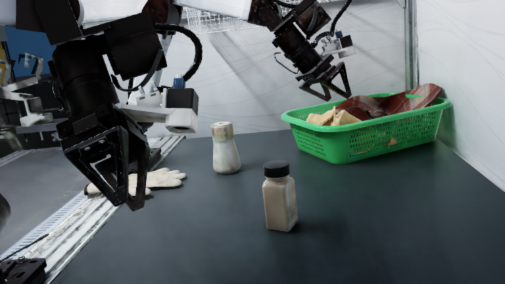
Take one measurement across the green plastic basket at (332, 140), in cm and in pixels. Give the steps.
Physical span: about 35.7 cm
Edge pixels: (295, 141), (442, 112)
Span in the image = sqrt((442 - 295)^2 + (141 - 112)^2) = 150 px
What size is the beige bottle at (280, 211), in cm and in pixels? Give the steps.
Physical span: about 8.8 cm
Edge pixels: (277, 178), (282, 231)
Span in the image = sqrt((282 - 277)^2 + (231 - 178)^2) = 53 px
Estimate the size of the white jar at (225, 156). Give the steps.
Physical span: about 7.7 cm
Edge pixels: (223, 140), (228, 173)
Span in the image = sqrt((228 - 223)^2 + (173 - 140)^2) = 33 px
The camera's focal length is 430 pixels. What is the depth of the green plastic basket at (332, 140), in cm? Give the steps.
Depth = focal length * physical span / span in the image = 430 * 35.7 / 150 = 102.3 cm
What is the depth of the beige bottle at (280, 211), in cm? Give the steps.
Depth = focal length * physical span / span in the image = 430 * 8.8 / 53 = 71.4 cm
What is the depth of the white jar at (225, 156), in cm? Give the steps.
Depth = focal length * physical span / span in the image = 430 * 7.7 / 33 = 100.3 cm
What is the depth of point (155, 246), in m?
0.70
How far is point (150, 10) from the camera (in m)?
0.97
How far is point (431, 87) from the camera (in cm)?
113.4
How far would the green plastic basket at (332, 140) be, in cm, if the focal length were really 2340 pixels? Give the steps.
Depth = focal length * physical span / span in the image = 2340 * 35.7 / 150 = 556.9 cm
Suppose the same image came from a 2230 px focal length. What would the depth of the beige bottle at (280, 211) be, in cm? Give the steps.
Depth = focal length * physical span / span in the image = 2230 * 8.8 / 53 = 370.3 cm
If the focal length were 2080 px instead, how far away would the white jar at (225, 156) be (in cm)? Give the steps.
Depth = focal length * physical span / span in the image = 2080 * 7.7 / 33 = 485.3 cm
